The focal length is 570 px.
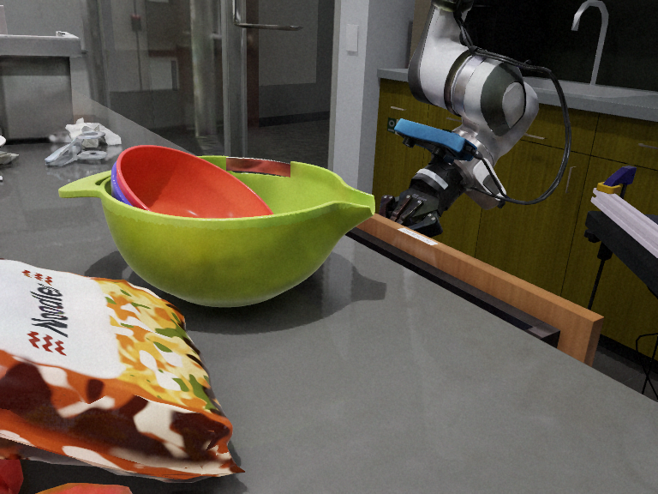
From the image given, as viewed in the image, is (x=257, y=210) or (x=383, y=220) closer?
(x=257, y=210)

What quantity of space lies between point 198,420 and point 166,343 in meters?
0.058

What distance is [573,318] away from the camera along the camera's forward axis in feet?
1.858

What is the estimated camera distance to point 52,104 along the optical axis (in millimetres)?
946

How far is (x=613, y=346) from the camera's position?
217.3 centimetres

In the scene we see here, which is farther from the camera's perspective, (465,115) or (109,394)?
(465,115)

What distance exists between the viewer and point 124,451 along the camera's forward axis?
0.244 meters

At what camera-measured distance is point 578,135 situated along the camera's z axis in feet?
6.785

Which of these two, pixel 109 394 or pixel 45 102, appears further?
pixel 45 102

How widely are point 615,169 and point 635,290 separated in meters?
0.427

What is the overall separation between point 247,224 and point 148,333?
9.8cm

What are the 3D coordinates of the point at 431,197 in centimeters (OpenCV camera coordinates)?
(15.5, -7.5, 86.4)

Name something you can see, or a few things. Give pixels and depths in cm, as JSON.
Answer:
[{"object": "green bowl", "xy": [233, 255], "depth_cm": 37.6}]

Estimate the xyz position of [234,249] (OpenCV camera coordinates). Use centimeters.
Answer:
(-6.2, 0.1, 37.4)

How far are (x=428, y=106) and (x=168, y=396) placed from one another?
2568 millimetres

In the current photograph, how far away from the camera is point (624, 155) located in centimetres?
194.3

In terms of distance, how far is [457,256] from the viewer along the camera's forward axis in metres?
0.691

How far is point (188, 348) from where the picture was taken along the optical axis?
0.322 meters
